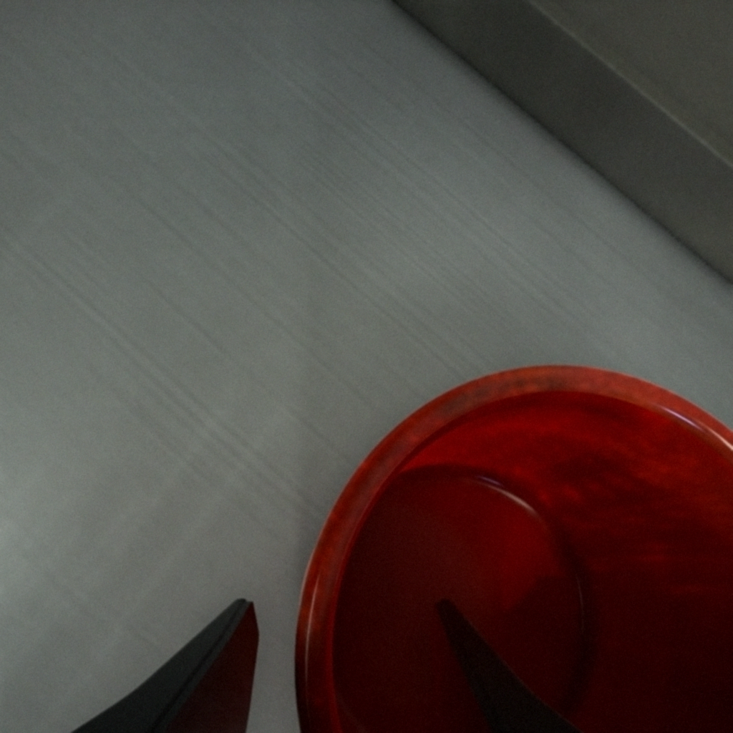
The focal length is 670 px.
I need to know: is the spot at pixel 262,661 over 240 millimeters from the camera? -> no
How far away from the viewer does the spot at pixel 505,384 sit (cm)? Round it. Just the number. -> 11
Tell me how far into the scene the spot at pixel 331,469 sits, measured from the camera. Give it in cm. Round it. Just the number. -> 18
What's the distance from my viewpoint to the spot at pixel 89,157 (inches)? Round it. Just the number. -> 8
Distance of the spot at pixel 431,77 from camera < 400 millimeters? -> yes
